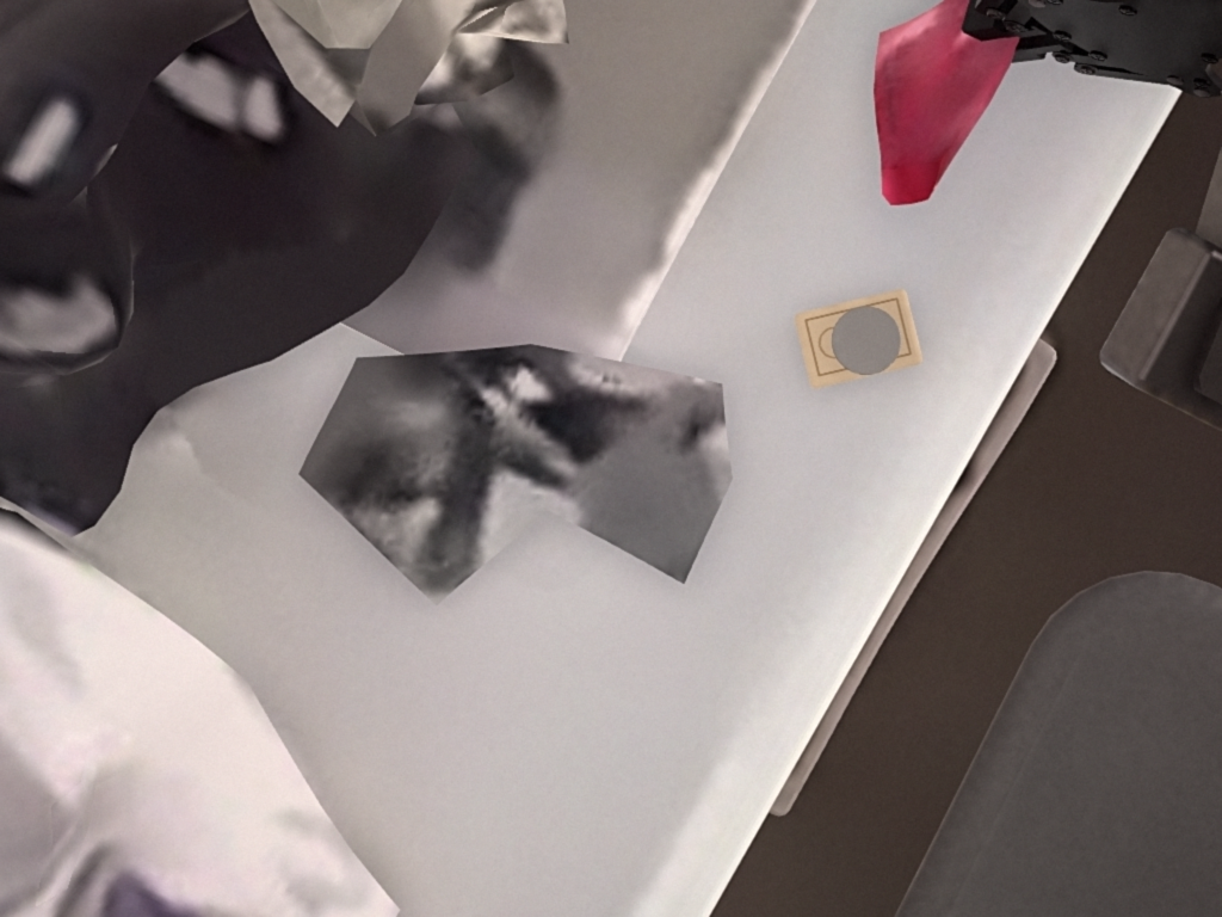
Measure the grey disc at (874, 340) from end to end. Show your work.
Actual span ≈ 2.3 cm
Edges: (832, 340), (900, 340)
Span in pixels = 900 - 832 = 68 px
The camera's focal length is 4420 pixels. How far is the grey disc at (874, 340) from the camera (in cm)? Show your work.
Depth = focal length × actual span / span in pixels = 4420 × 2.3 / 68 = 149.5 cm
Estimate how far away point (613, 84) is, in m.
1.483
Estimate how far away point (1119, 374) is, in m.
1.283
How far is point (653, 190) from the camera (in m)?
1.475
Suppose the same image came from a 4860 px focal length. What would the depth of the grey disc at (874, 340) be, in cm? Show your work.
Depth = focal length × actual span / span in pixels = 4860 × 2.3 / 68 = 164.4 cm
